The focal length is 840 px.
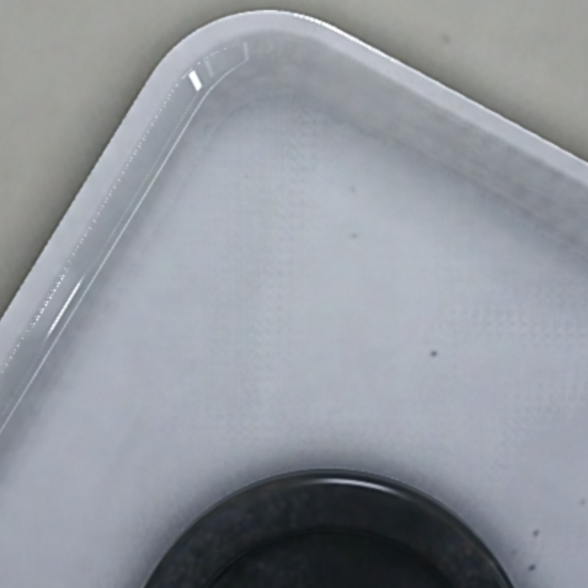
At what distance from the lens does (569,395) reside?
19.9 centimetres

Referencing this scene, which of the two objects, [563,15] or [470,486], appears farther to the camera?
[563,15]

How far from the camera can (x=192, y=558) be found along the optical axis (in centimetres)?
18.2

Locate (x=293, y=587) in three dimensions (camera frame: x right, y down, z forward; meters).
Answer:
(0.000, 0.065, 0.182)

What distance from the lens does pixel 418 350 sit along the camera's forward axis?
0.663 feet

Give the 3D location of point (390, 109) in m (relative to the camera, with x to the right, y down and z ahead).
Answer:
(0.024, -0.045, 0.207)

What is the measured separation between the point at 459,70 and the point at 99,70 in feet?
0.303

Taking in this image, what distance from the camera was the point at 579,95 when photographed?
21.5 cm

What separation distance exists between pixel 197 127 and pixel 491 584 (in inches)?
5.05

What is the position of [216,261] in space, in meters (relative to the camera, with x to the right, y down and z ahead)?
(-0.019, -0.008, 0.207)

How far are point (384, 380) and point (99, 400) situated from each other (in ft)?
0.225

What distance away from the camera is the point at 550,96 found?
215 millimetres

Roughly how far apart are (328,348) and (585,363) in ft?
0.206

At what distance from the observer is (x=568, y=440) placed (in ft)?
0.648

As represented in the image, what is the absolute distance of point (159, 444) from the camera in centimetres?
20.1

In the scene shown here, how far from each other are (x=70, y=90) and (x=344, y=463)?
0.117 m

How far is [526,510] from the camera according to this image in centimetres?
19.5

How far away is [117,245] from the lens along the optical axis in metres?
0.206

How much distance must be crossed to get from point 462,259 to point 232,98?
0.070 metres
